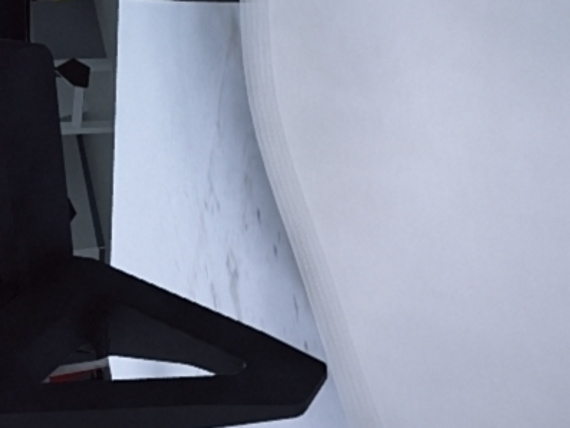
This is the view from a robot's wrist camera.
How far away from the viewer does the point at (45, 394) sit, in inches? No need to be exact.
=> Somewhere near 7 inches.
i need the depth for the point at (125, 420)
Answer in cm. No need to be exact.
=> Its depth is about 17 centimeters.
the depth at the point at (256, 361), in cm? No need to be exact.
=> It's roughly 18 centimeters from the lens.
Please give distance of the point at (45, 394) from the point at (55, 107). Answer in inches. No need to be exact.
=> Approximately 3 inches.
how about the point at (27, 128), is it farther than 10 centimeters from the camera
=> Yes
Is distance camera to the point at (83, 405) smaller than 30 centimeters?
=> Yes
